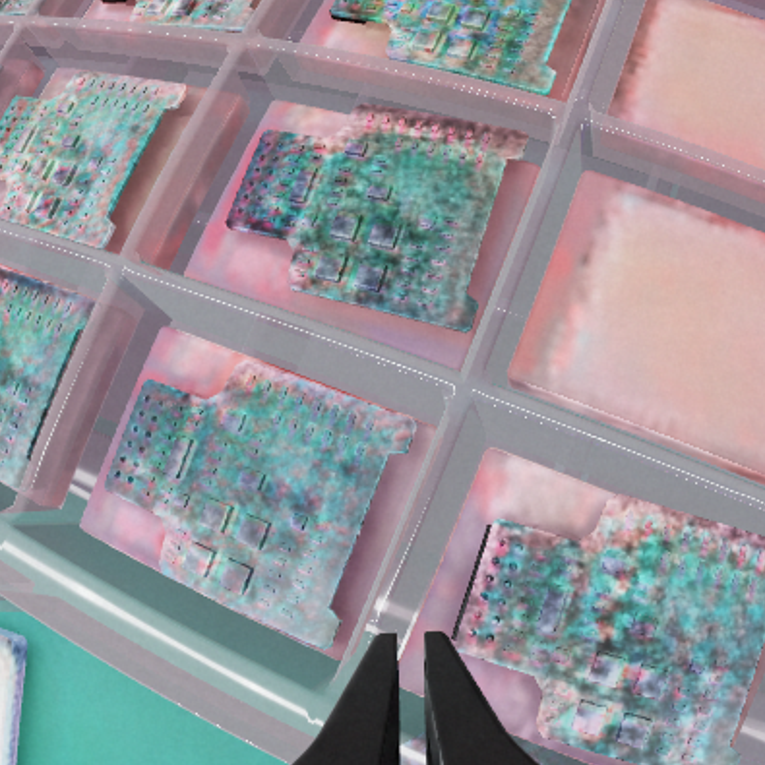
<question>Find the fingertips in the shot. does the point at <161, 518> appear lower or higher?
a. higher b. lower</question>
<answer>a</answer>
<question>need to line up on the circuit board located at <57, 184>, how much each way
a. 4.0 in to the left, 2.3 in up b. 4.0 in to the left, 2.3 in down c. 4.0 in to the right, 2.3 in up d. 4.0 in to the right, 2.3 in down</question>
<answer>a</answer>
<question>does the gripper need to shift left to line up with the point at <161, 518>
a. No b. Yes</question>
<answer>b</answer>
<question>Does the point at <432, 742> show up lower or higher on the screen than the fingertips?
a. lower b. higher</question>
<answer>a</answer>
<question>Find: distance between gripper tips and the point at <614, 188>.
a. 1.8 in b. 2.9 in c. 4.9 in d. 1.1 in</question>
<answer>c</answer>
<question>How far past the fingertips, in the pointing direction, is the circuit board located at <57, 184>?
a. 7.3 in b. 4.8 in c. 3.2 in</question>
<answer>b</answer>
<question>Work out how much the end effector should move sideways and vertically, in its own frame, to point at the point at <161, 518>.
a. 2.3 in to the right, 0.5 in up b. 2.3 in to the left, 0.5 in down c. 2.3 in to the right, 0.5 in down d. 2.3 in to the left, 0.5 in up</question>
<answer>b</answer>
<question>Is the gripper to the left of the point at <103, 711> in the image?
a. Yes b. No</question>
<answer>b</answer>
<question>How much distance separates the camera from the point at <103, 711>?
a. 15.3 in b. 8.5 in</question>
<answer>b</answer>
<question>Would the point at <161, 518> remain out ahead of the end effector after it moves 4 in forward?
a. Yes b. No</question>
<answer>b</answer>
